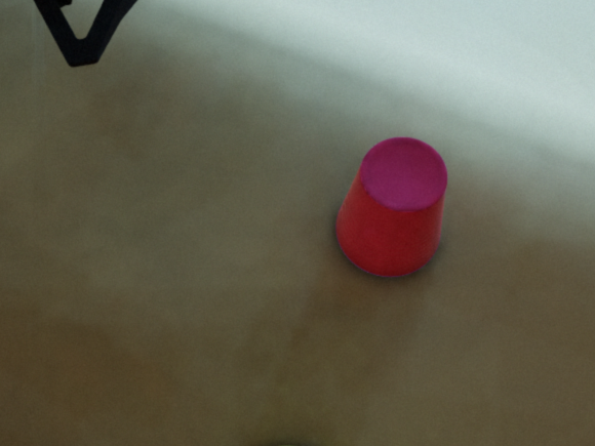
### From this vantage point, how far off is the pink plastic cup located at column 406, row 238?
A: 18 cm B: 36 cm C: 73 cm
B

### What depth would a depth sensor at the camera report for the point at column 180, row 337?
A: 39 cm B: 25 cm
A

### Quick one: depth of the point at column 207, row 375?
A: 38 cm B: 22 cm
A

### I need the actual distance from the point at column 465, row 422 to the pink plastic cup located at column 406, row 238, not the on-screen one.
A: 13 cm B: 26 cm C: 18 cm
A

### Depth of the point at column 424, row 435 from the viewer?
A: 59 cm B: 14 cm C: 22 cm D: 36 cm
D

### What distance separates the point at column 216, row 264 from the camera?
A: 194 cm B: 42 cm C: 19 cm D: 90 cm
B

### Guess how far the point at column 402, row 43 is from the lens.
A: 30 cm B: 49 cm
B

### The point at column 465, row 422 closer than 60 cm to the lens?
A: Yes B: No
A

